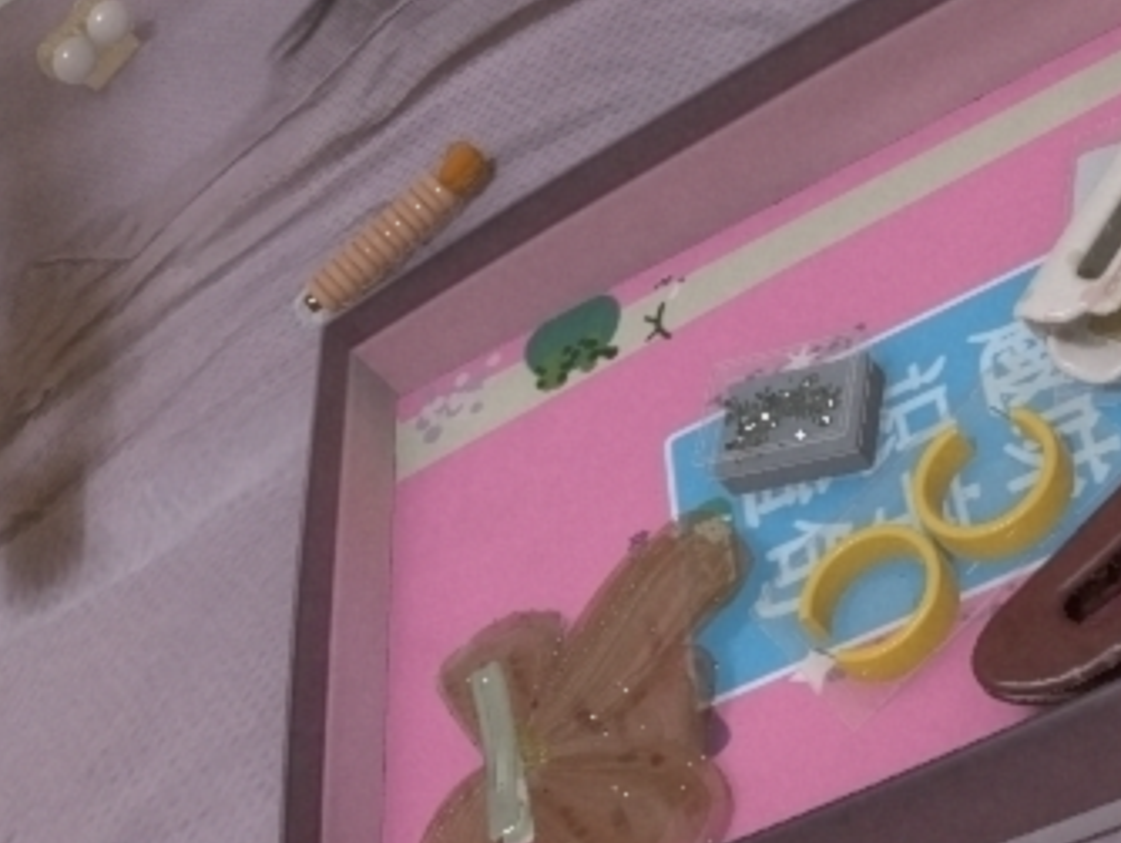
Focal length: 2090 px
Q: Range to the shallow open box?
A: Approximately 59.7 cm
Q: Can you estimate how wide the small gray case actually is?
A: Approximately 5.0 cm
